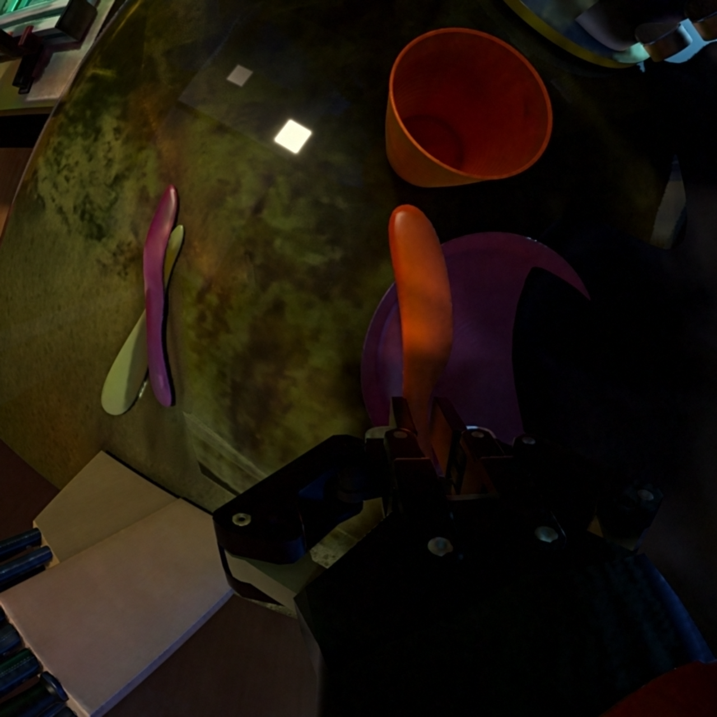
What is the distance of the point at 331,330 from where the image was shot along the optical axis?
0.255 m

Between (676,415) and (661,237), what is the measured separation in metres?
0.166

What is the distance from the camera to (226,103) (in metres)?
0.200

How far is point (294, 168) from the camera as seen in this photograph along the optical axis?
0.219 meters

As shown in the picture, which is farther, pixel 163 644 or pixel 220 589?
pixel 220 589

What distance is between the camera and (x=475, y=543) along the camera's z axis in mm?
75

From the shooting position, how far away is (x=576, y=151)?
0.218 meters

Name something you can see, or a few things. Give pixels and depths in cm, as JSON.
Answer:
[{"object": "orange knife", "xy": [427, 362], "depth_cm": 15.7}, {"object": "orange cup", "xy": [498, 101], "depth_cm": 15.5}, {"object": "pale utensil", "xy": [117, 380], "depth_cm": 25.3}]

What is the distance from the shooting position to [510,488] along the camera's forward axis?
0.087m

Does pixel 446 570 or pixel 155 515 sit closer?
pixel 446 570

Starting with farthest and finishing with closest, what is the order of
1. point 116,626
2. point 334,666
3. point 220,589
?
1. point 220,589
2. point 116,626
3. point 334,666

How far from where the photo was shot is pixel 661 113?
0.201 m

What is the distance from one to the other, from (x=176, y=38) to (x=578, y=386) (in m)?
0.412

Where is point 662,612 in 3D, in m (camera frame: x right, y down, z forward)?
(0.039, 0.033, 0.027)

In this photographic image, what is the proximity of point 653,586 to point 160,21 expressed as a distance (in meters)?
0.382

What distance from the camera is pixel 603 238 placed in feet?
0.753

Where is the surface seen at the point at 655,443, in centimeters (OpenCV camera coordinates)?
(22.1, 6.3, 20.3)

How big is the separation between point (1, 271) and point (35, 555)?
0.838ft
